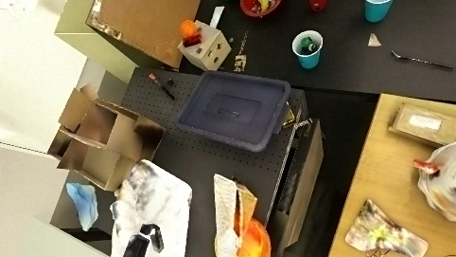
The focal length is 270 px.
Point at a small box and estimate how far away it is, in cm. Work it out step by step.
Location: (432, 134)
Endpoints: (424, 142), (433, 112)
Span in pixels = √((433 - 424)² + (142 - 112)²) = 31 px
Real span ≈ 8.9 cm
Distance from the camera = focal length · real span / span in pixels = 270 · 8.9 / 31 = 77.5 cm
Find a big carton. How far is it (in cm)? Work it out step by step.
Location: (96, 154)
Endpoints: (87, 178), (121, 106)
Span in pixels = √((121 - 87)² + (178 - 106)²) = 80 px
Real span ≈ 29.8 cm
Distance from the camera = focal length · real span / span in pixels = 270 · 29.8 / 80 = 100.6 cm
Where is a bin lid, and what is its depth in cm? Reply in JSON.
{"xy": [214, 111], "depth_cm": 94.0}
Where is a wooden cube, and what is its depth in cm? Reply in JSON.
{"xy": [207, 64], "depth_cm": 108.4}
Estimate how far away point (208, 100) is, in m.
0.969
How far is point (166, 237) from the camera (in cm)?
86.7
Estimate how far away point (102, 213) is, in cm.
109.4
